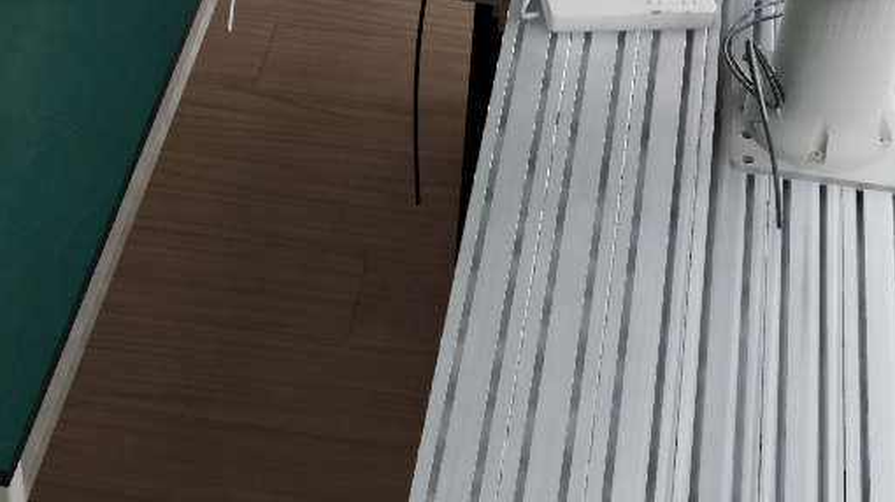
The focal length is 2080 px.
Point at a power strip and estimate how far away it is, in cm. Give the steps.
Location: (564, 6)
Endpoints: (542, 5), (713, 1)
Size in pixels = √((713 − 542)² + (5 − 1)²) = 171 px
Physical size ≈ 20.7 cm
Distance = focal length × physical size / size in pixels = 2080 × 20.7 / 171 = 251.8 cm
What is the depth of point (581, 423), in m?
1.978
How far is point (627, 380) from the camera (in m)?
2.027
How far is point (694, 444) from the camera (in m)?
1.982
